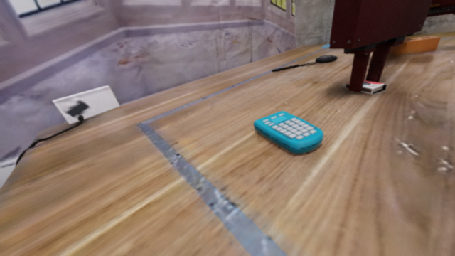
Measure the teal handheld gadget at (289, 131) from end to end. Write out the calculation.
True span ≈ 9.1 cm
Edge pixels: (263, 117), (317, 147)
Span in pixels = sqrt((317 - 263)^2 + (147 - 117)^2) = 62 px
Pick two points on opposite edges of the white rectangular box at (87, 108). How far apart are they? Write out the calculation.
True span ≈ 7.5 cm
Edge pixels: (82, 92), (90, 117)
Span in pixels = sqrt((90 - 82)^2 + (117 - 92)^2) = 26 px
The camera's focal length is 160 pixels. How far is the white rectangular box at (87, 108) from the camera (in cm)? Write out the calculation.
Distance = focal length * true span / span in pixels = 160 * 7.5 / 26 = 46.2 cm
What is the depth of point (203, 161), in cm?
22.1
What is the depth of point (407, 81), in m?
0.34
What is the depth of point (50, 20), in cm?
43.7
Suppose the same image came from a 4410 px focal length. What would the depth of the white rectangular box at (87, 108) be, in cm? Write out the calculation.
Distance = focal length * true span / span in pixels = 4410 * 7.5 / 26 = 1272.1 cm
